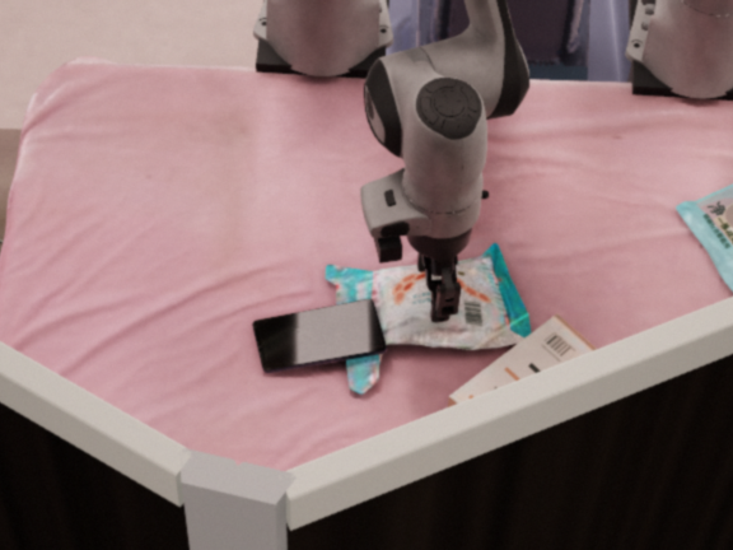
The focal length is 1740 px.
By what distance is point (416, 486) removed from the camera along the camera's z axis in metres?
0.870

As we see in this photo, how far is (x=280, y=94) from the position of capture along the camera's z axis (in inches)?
90.40

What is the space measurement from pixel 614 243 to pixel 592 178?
104mm

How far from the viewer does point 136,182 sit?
2206 mm

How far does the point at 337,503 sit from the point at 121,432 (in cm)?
10.9

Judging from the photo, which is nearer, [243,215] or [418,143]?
[418,143]

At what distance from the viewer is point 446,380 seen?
2050mm

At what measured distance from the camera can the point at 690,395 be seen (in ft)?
3.049

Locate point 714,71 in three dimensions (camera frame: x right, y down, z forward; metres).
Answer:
(0.453, -0.264, 2.269)

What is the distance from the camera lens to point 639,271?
2147mm

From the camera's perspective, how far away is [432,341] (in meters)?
2.056

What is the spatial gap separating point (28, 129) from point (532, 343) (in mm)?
717

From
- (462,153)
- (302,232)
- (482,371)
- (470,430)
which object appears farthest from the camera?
(302,232)

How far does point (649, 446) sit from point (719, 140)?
4.507ft

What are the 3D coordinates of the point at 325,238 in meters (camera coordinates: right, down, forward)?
(-0.051, -0.045, 2.163)

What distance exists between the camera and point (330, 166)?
2230mm

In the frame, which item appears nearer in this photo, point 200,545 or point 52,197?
point 200,545
